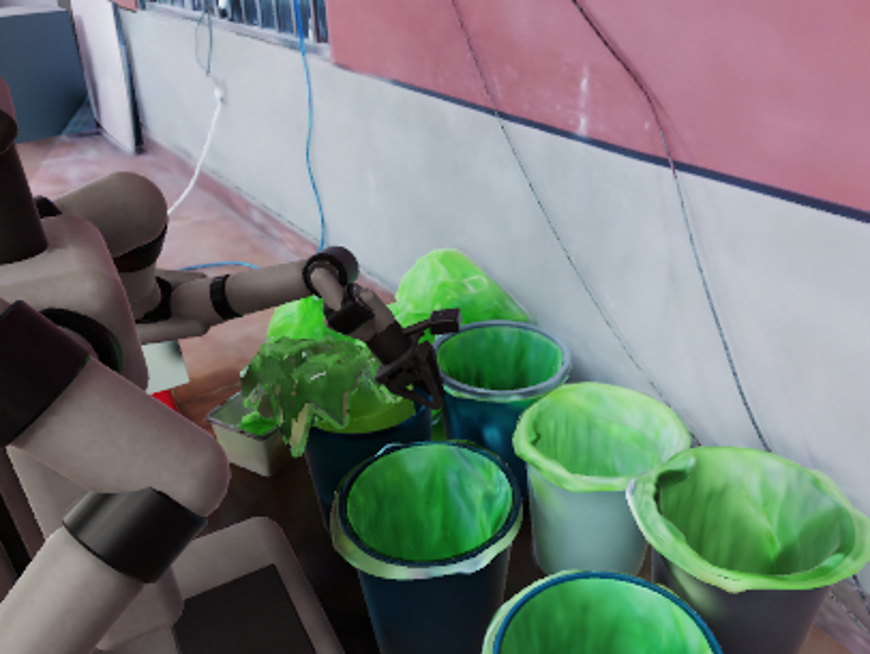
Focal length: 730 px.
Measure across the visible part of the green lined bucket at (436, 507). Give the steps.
Actual span ≈ 21.9 cm
Opposite edges: (349, 562), (507, 562)
Span in pixels = 507 - 349 = 158 px
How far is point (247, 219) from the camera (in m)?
2.731
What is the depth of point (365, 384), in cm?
117.9
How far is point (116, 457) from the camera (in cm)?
53.2
